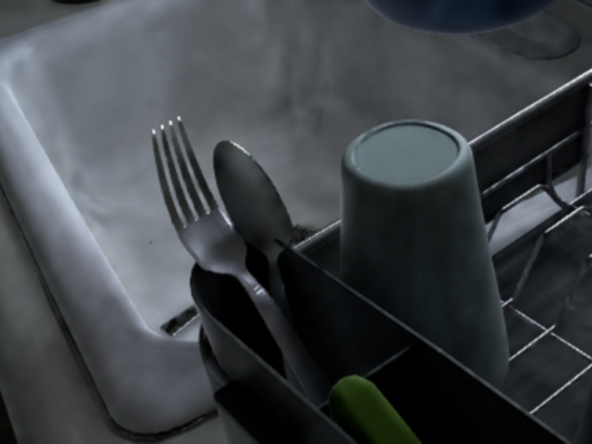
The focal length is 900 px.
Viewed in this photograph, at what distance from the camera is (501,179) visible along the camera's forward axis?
1.746 feet

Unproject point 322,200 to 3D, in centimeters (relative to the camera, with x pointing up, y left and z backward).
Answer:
(2.4, -2.9, -100.7)

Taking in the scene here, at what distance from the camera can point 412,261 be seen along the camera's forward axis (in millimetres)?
394

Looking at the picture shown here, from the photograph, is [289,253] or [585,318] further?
[585,318]

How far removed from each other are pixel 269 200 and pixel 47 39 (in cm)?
66.4

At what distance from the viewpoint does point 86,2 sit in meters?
1.061

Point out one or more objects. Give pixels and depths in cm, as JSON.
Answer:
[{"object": "spoon", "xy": [244, 211], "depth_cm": 40.4}, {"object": "fork", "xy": [228, 254], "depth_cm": 39.8}]

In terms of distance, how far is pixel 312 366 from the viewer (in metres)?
0.394

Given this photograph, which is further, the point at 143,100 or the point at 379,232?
the point at 143,100

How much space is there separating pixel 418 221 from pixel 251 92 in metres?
0.744

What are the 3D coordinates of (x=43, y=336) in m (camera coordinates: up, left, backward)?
(-0.077, 0.170, -0.607)

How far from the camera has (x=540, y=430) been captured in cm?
30.5

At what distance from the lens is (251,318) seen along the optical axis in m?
0.438

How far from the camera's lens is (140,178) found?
1.065 metres

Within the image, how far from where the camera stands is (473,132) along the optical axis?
0.851m

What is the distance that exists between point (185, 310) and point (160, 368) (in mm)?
342
